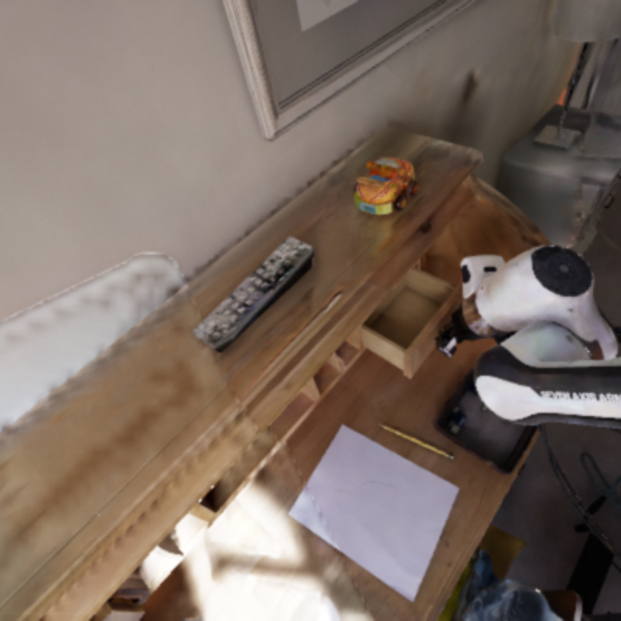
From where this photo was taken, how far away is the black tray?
831 millimetres.
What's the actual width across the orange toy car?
109 millimetres.
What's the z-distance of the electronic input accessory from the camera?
613 millimetres.
